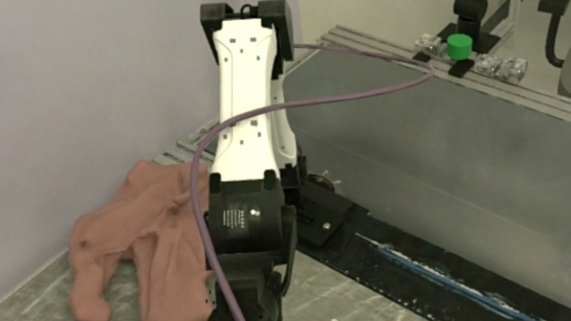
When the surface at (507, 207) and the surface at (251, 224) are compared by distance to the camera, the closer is the surface at (251, 224).
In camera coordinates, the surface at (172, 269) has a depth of 38.5 in.
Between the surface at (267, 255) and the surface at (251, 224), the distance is 1.8 in.
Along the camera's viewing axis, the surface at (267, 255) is 25.2 in out.
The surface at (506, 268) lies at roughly 37.3 in from the camera.
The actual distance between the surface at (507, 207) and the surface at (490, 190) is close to 1.8 in.
